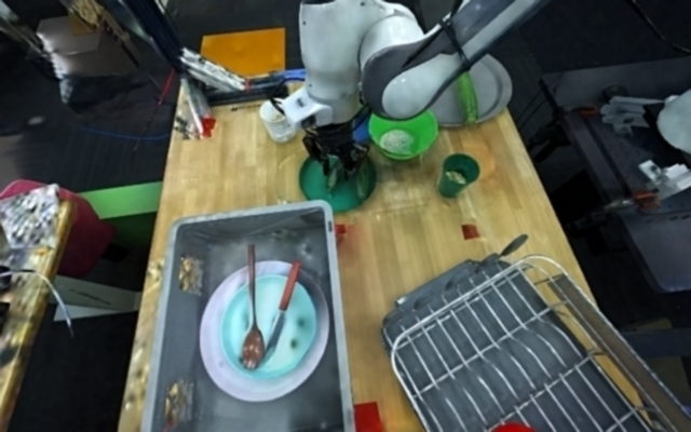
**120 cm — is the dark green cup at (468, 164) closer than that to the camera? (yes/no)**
Yes.

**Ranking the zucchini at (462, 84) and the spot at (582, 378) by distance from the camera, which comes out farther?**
zucchini at (462, 84)

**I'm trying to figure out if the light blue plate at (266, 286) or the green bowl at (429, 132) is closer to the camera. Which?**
light blue plate

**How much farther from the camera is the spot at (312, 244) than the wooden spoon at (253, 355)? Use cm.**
9.5

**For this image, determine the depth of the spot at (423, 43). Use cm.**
30.9

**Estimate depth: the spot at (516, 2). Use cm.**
28.8

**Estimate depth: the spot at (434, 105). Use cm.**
75.3

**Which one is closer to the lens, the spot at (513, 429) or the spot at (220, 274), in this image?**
spot at (513, 429)

